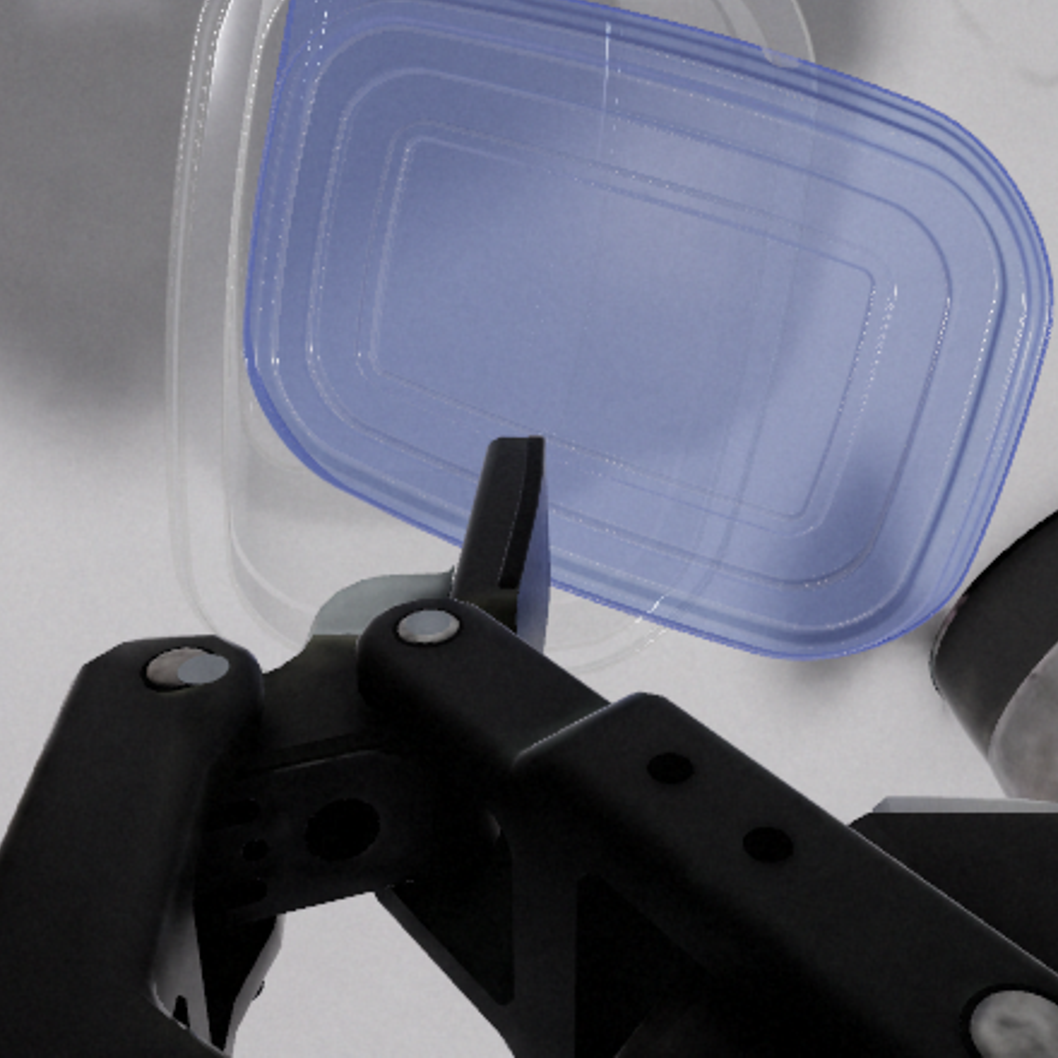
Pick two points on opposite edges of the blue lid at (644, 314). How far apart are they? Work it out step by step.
Actual span: about 16.0 cm
Opposite edges: (255, 190), (1021, 435)
Apparent span = sqrt((1021 - 255)^2 + (435 - 190)^2) = 804 px
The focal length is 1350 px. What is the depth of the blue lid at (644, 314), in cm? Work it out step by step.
Depth = focal length * actual span / apparent span = 1350 * 16.0 / 804 = 26.9 cm
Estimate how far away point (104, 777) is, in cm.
9.2
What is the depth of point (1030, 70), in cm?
34.7
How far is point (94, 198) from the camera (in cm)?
27.6
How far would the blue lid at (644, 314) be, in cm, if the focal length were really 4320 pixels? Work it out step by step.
Depth = focal length * actual span / apparent span = 4320 * 16.0 / 804 = 86.0 cm
